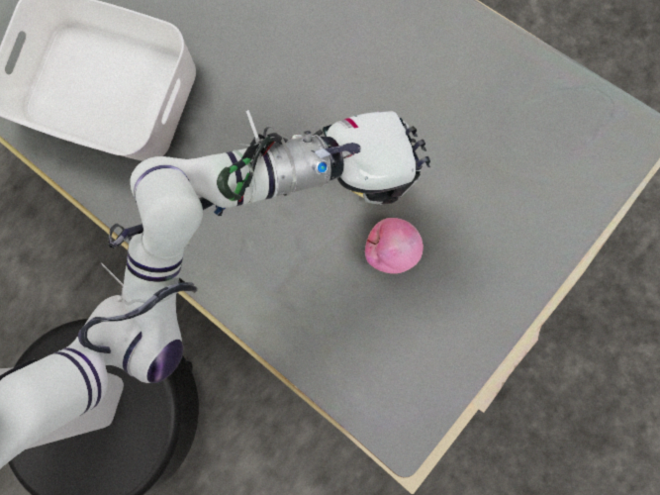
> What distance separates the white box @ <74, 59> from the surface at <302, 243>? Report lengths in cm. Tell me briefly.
Roughly 48.2 centimetres in a straight line.
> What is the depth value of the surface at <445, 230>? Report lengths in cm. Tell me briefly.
Estimated at 100.2 centimetres.
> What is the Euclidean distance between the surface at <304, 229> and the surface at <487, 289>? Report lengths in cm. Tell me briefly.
~27.7 centimetres
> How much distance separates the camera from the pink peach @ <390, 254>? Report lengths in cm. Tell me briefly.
93.5 centimetres or so.
